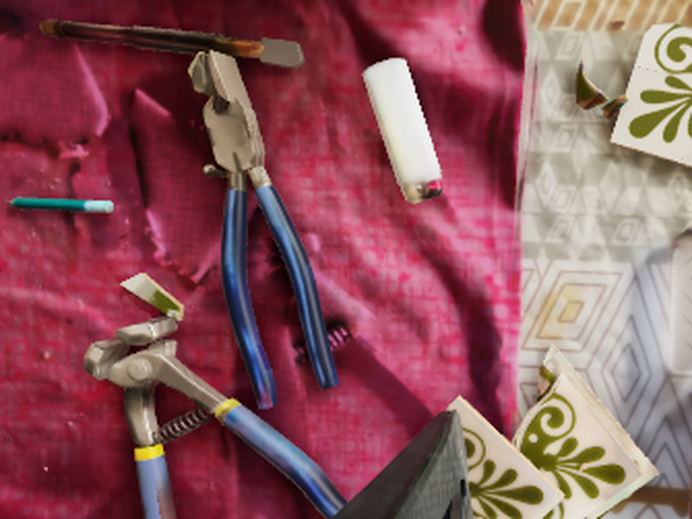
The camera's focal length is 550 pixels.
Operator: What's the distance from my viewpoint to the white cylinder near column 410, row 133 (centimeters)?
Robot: 31.0
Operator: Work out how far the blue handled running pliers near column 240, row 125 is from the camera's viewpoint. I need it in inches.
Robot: 13.5
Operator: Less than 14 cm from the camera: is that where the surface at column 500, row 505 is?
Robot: no
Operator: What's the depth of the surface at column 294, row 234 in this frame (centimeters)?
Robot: 33.7
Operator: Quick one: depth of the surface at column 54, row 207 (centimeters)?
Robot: 40.3
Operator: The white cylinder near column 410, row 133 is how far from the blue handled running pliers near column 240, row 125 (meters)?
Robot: 0.094
